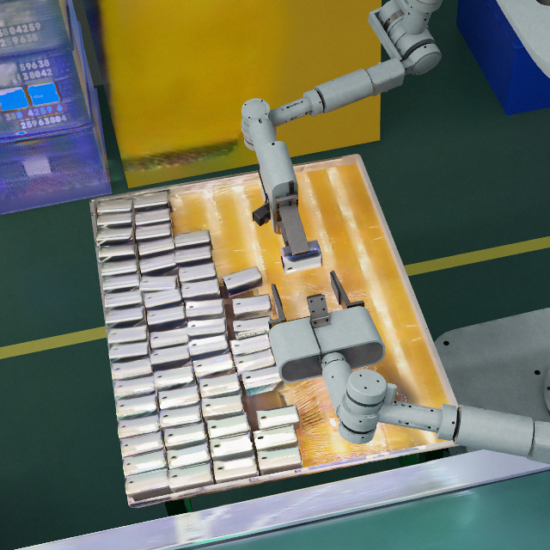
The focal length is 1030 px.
Comparing point x=157, y=288 and the blue crate at x=85, y=159, the more distant object is the blue crate at x=85, y=159.
Of point x=31, y=25 and point x=276, y=174, the one sitting further away is point x=31, y=25.
Going straight from the blue crate at x=85, y=159 to point x=292, y=21 covers seventy-three centimetres.
The distance from the camera to point x=292, y=21 is two hundred eighty-one centimetres.
